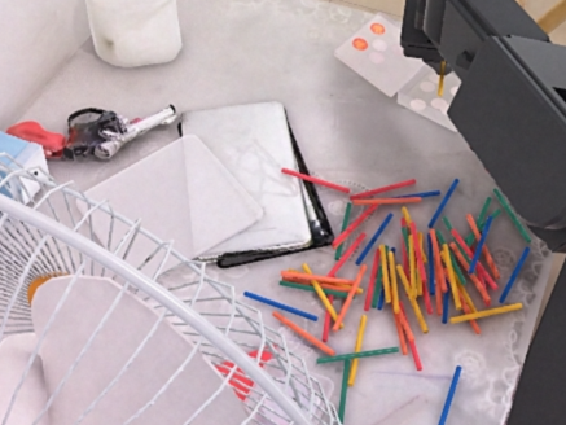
3D distance between the toy revolver seen at (108, 140) and the white flat slab seen at (236, 140) - 0.137m
the toy revolver seen at (108, 140) camera depth - 1.032m
Euclidean distance the spot at (422, 327) to the spot at (87, 75) - 0.509m
estimated 3D distance, the spot at (144, 149) to the spot at (417, 183) - 0.299m
